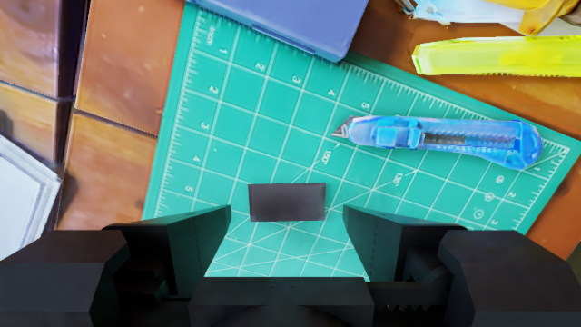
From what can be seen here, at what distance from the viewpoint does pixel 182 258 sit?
10.7 cm

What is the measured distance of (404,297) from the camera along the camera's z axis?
82mm

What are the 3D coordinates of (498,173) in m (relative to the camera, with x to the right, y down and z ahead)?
(0.159, 0.008, 0.184)

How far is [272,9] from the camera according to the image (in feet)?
0.433

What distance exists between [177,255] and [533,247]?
133 mm

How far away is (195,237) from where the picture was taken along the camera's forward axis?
0.118 metres

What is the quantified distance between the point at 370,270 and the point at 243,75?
140 mm

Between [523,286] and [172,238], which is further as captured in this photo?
[172,238]

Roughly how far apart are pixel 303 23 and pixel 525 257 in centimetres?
14.0

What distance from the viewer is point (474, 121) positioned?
16.2cm

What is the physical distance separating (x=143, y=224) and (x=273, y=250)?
0.121 meters

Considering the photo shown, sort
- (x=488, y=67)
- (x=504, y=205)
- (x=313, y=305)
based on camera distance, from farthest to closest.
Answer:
(x=504, y=205)
(x=488, y=67)
(x=313, y=305)

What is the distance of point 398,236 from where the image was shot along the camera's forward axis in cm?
9.8

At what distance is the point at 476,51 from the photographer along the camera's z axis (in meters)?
0.152

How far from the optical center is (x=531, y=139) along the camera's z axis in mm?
166

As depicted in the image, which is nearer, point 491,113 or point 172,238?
point 172,238

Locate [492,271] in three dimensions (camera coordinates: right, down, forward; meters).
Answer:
(0.061, 0.033, 0.073)
